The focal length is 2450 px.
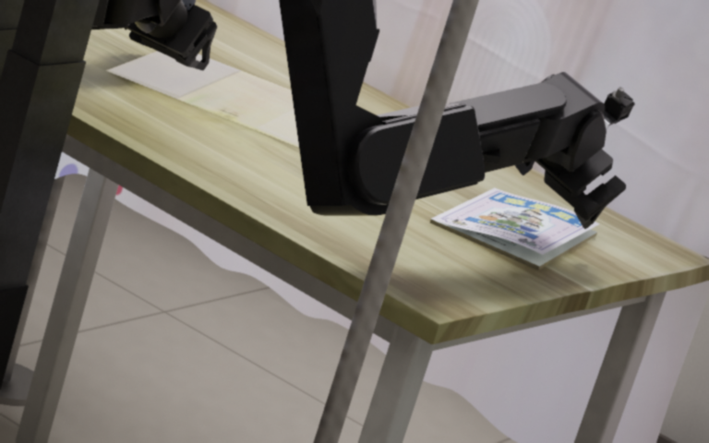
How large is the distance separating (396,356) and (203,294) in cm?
187.3

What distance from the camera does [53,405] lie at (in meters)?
3.669

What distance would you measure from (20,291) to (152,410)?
1.282 m

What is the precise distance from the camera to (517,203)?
9.753 feet

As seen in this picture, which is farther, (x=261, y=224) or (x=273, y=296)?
(x=273, y=296)

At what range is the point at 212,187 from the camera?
273.5cm

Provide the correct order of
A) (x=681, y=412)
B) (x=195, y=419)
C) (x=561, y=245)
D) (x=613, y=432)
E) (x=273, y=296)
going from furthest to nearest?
(x=273, y=296), (x=681, y=412), (x=195, y=419), (x=613, y=432), (x=561, y=245)

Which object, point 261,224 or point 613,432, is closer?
point 261,224

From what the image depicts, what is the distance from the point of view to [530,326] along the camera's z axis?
2802 millimetres

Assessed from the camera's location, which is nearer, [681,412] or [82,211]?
[82,211]

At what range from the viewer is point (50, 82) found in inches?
101.10

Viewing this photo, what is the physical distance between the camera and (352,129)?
248.7 cm

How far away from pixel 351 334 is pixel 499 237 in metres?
0.579

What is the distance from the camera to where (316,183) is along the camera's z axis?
251.2cm

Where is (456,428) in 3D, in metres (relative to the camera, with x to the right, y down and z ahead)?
(0.176, 0.358, 4.230)

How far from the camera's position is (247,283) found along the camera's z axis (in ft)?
15.036

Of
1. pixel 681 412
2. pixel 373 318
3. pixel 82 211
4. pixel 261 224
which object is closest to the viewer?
pixel 373 318

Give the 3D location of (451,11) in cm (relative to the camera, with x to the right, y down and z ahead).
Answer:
(8.6, -18.5, 216.1)

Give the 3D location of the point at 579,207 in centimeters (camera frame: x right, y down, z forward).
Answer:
(25.5, -1.6, 277.9)

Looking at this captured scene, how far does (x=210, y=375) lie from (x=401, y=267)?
1510 millimetres

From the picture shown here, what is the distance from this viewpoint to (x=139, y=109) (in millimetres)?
2922

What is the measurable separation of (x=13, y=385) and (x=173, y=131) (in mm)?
1083

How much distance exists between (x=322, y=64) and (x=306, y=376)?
6.027ft
